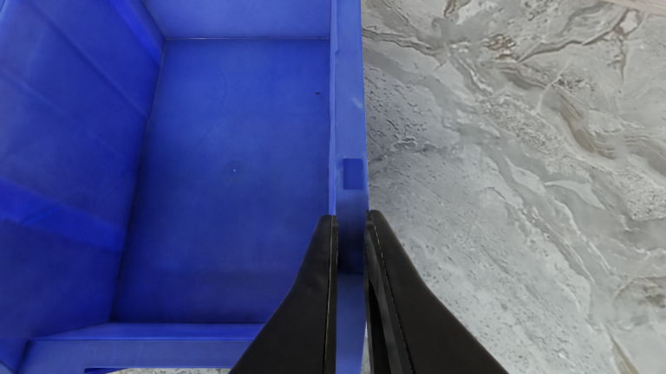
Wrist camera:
Of the spot at (455, 179) and the spot at (517, 339), the one with the larger depth is the spot at (455, 179).
Measured from the camera, the closer of the spot at (123, 15) and the spot at (367, 35) is the spot at (123, 15).
The depth of the spot at (539, 310) is 20.5 cm.
The camera sees the spot at (315, 165) at a depth of 23.3 cm.
